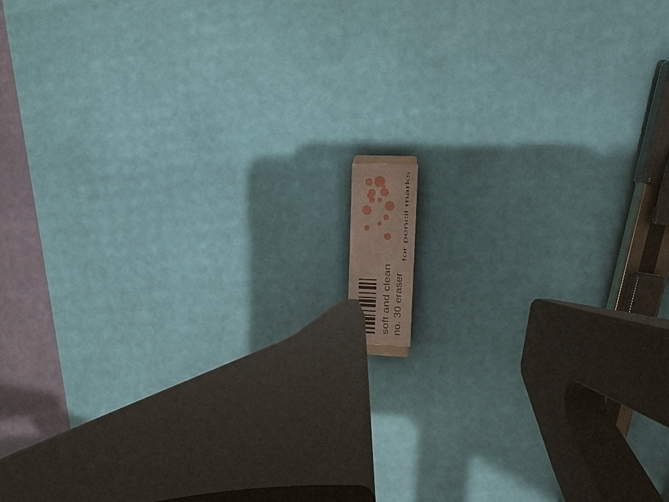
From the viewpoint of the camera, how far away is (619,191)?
0.393 ft

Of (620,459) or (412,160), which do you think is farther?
(412,160)

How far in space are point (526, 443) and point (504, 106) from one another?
9.1 centimetres

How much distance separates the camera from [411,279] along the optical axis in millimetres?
118

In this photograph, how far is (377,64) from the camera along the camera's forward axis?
12.3 centimetres

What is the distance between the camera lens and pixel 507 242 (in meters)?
0.124

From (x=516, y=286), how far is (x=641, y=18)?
0.237ft

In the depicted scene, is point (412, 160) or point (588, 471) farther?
point (412, 160)

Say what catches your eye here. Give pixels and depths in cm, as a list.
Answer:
- small white patterned eraser [377, 194]: 11.7 cm

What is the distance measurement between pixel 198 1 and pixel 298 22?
28mm

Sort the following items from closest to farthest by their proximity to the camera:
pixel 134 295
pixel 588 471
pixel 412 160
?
1. pixel 588 471
2. pixel 412 160
3. pixel 134 295

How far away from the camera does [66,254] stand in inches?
5.50

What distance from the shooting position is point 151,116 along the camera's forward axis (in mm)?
132

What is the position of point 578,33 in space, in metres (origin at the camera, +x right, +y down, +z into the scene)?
(0.061, -0.054, 0.117)

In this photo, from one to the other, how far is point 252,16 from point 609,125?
97mm

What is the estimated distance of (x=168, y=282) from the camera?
0.137 metres

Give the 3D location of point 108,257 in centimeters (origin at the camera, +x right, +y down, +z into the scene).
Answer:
(-6.6, 0.2, 13.8)

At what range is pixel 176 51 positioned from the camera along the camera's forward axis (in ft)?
0.424
